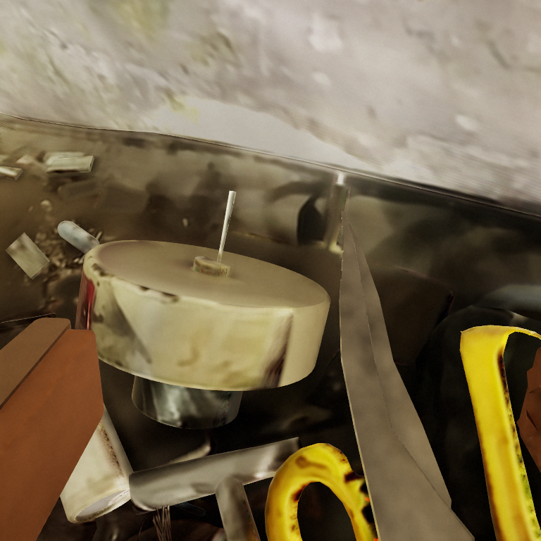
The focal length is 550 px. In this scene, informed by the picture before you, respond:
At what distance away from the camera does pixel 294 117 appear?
26.2cm

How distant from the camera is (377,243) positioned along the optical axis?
0.922 ft

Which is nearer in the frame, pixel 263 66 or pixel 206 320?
pixel 206 320

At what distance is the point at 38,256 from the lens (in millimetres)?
301

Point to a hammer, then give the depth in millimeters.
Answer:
[241,525], 192 millimeters

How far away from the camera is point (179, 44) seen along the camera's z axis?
253 mm

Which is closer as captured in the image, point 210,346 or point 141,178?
point 210,346

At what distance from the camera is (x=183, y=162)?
0.311 metres

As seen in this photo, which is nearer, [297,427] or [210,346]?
[210,346]

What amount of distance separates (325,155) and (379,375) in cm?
12.0

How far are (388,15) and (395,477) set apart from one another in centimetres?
16.2

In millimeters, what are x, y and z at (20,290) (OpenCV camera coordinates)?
(-134, 11, 294)

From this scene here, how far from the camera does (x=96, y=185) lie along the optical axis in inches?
12.77

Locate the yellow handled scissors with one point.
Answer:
[411,504]

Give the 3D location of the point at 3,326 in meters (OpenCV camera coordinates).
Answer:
(-0.137, 0.029, 0.281)

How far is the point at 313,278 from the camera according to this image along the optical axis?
0.947 feet

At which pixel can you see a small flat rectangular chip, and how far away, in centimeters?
(30,254), 30.1 centimeters

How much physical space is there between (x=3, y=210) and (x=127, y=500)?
0.602 feet

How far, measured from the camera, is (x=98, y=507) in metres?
0.231

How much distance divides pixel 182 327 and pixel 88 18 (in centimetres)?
17.1
